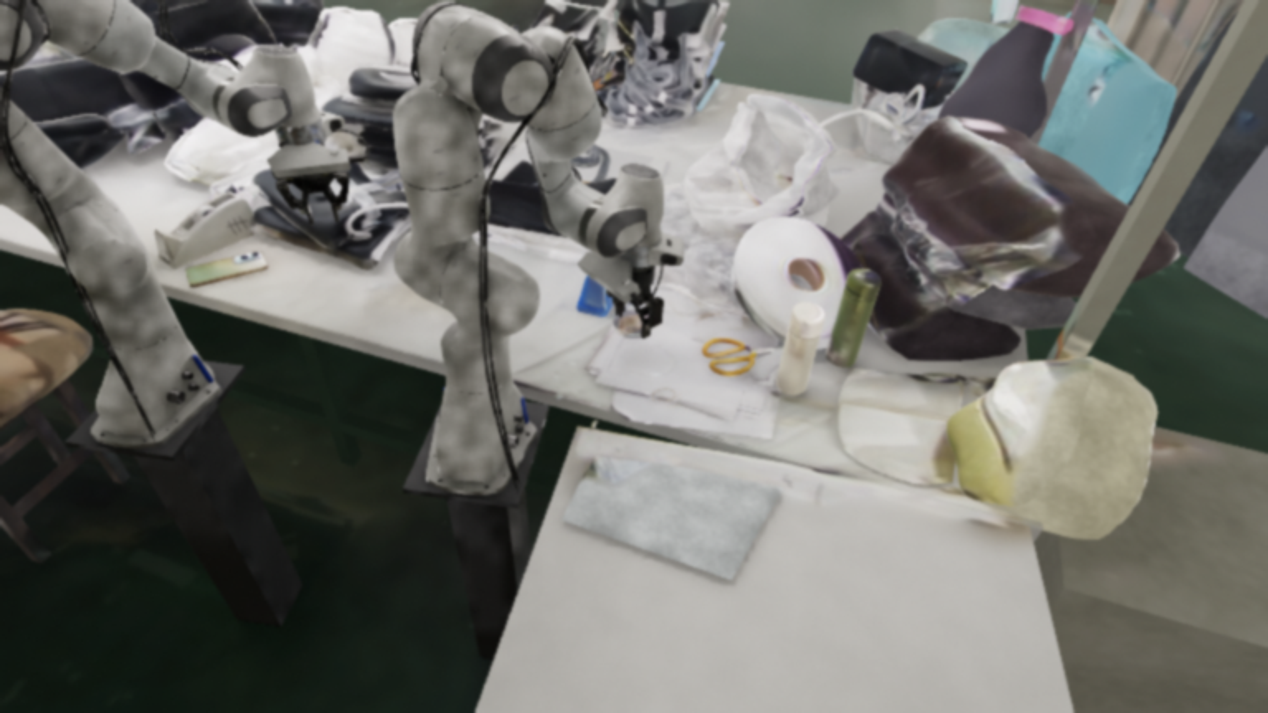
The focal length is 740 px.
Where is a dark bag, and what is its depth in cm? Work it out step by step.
Position in the image: (961, 288)
Edge pixels: (890, 235), (1054, 328)
Span in pixels = √((1054 − 890)² + (328 − 235)²) = 189 px
Physical span ≈ 38.7 cm
Depth = focal length × physical span / span in pixels = 740 × 38.7 / 189 = 151.5 cm
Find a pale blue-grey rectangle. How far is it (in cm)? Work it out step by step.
Position in the image: (720, 507)
Edge pixels: (584, 473), (757, 534)
Span in pixels = √((757 − 584)² + (534 − 473)²) = 183 px
Physical span ≈ 30.9 cm
Depth = focal length × physical span / span in pixels = 740 × 30.9 / 183 = 125.0 cm
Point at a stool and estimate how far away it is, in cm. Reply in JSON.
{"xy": [47, 342], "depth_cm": 176.1}
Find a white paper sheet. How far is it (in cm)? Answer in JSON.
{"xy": [666, 360], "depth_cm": 151.5}
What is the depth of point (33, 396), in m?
1.71
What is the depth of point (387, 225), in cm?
178.7
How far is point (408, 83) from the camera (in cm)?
197.3
